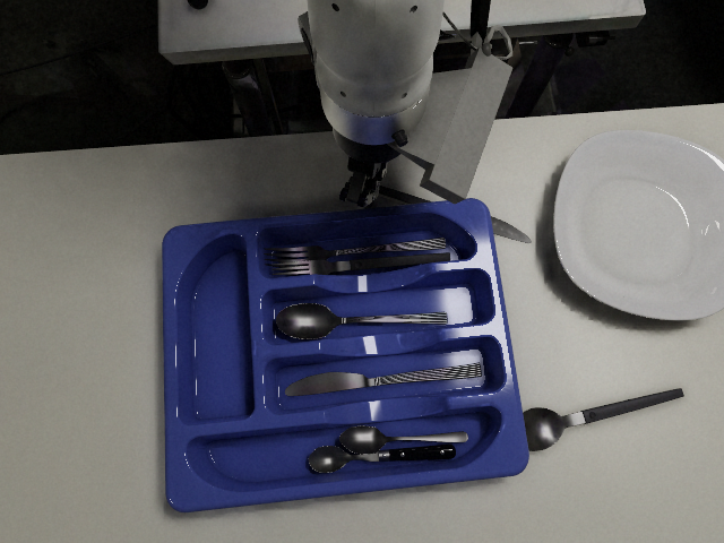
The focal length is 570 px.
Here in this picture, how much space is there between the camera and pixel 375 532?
1.860 ft

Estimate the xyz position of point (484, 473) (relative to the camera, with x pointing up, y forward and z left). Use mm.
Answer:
(-192, 537, -117)

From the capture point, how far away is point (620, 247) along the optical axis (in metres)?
0.634

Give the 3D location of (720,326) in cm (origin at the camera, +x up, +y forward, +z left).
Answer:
(-6.0, 61.6, -39.3)

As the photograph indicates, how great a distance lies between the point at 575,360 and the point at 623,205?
190mm

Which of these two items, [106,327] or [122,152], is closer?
[106,327]

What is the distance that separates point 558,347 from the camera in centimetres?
61.1

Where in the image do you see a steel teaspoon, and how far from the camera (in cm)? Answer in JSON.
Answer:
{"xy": [358, 444], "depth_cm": 57.9}

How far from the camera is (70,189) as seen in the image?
65.9cm

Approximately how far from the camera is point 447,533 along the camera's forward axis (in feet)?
1.857

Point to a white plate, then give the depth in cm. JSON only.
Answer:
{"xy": [612, 198], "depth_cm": 64.8}

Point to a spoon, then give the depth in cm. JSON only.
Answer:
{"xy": [311, 325], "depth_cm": 61.5}

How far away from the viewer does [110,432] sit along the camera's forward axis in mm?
592

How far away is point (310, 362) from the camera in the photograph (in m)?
0.600

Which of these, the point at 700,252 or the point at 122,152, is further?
the point at 122,152

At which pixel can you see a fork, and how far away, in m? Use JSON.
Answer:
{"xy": [372, 264], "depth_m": 0.620}

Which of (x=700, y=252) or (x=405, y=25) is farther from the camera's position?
(x=700, y=252)

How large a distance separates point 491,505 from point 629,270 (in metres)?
0.295

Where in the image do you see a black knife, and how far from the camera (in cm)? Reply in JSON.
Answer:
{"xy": [518, 235], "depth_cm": 64.1}

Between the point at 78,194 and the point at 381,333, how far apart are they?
383mm

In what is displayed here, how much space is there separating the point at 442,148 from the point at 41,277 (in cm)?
46.8

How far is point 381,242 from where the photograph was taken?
0.640 m

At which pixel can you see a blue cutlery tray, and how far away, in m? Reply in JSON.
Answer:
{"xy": [204, 346], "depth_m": 0.612}
